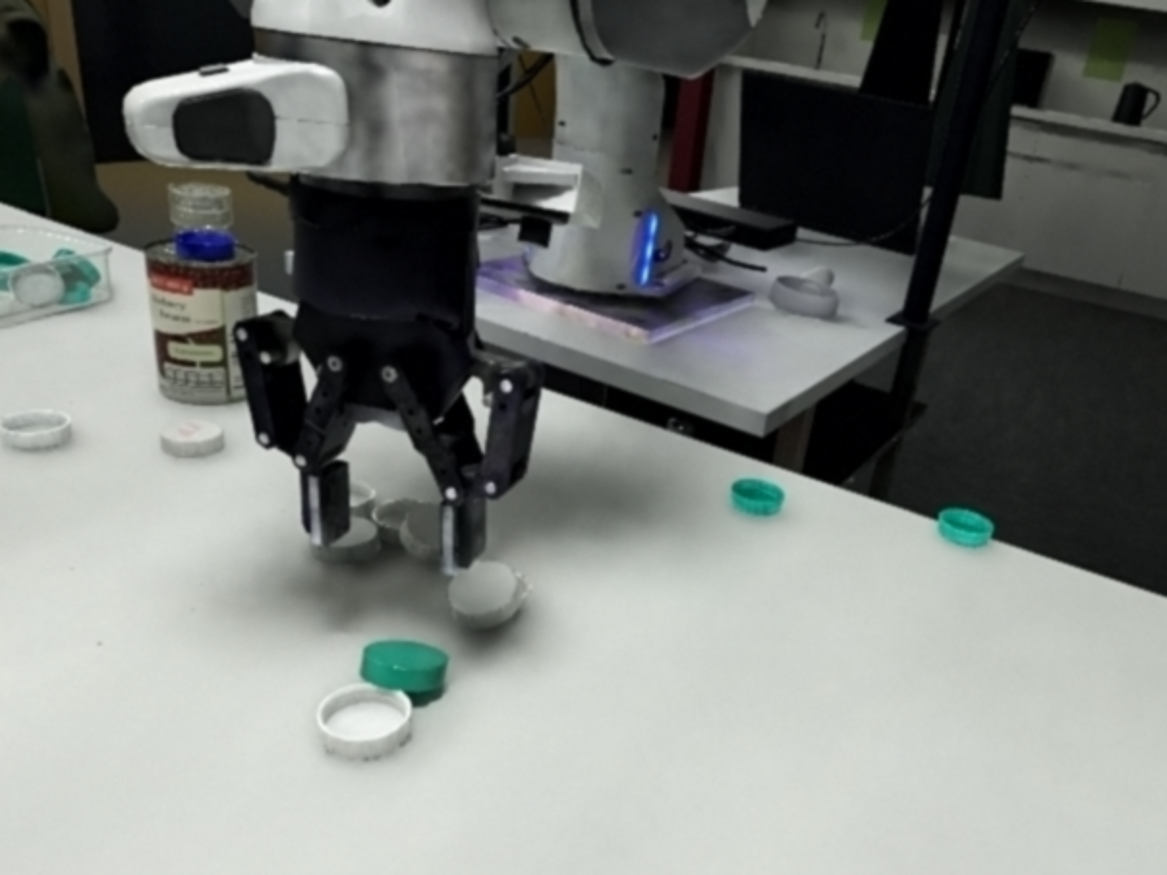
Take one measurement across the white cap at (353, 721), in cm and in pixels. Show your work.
True span ≈ 4.2 cm
Edges: (319, 721), (409, 721)
Span in the image = 409 - 319 = 90 px
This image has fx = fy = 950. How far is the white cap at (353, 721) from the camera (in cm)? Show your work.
Distance = focal length × true span / span in the image = 950 × 4.2 / 90 = 44.3 cm
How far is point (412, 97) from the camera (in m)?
0.339
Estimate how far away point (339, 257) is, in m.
0.362
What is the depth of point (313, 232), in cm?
36.3
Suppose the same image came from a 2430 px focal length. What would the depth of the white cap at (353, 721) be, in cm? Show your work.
Distance = focal length × true span / span in the image = 2430 × 4.2 / 90 = 113.4 cm
